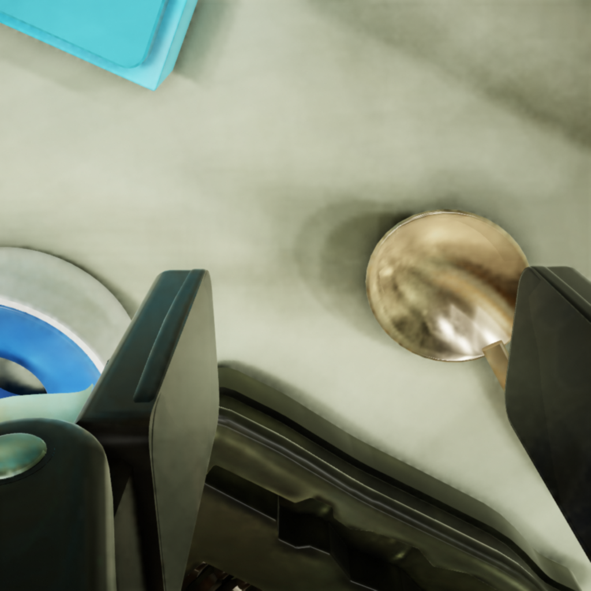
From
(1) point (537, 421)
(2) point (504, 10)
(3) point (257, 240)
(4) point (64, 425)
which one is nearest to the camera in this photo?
(4) point (64, 425)

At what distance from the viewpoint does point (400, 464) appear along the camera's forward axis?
17.1 centimetres

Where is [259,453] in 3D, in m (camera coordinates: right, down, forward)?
(-0.008, 0.034, 0.145)

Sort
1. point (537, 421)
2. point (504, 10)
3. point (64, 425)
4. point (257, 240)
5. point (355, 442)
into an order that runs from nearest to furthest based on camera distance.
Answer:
point (64, 425)
point (537, 421)
point (504, 10)
point (257, 240)
point (355, 442)

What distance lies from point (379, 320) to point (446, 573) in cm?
8.3

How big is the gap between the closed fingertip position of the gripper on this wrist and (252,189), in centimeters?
6.1

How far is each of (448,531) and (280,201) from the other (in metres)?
0.09

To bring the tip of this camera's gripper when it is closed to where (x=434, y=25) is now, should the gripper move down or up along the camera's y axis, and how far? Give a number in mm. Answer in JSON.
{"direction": "up", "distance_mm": 56}

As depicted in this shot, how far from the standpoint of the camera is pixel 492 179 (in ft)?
0.46

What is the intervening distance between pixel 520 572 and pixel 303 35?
13.5 cm

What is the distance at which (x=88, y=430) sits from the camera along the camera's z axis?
0.165 ft

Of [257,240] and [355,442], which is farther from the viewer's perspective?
[355,442]

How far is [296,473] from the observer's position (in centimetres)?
14.8

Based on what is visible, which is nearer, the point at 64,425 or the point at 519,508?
the point at 64,425

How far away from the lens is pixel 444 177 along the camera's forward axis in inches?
5.50

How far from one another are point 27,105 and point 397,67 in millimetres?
73

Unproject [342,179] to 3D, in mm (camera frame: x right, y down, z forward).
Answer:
(10, -24, 140)

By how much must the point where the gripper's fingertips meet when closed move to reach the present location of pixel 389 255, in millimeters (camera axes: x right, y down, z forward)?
(11, -13, 45)

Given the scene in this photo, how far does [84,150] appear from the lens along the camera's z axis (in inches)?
5.37

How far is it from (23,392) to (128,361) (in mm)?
120

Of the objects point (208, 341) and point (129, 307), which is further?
point (129, 307)

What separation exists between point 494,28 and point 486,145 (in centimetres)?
2.3

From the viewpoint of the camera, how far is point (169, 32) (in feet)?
0.35

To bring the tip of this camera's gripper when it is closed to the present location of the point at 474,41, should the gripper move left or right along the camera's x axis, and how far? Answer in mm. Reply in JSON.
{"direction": "right", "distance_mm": 26}

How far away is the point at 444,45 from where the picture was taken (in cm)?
12.7

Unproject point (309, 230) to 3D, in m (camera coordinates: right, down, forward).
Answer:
(0.003, -0.014, 0.145)

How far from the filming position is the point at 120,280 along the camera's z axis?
15.0cm
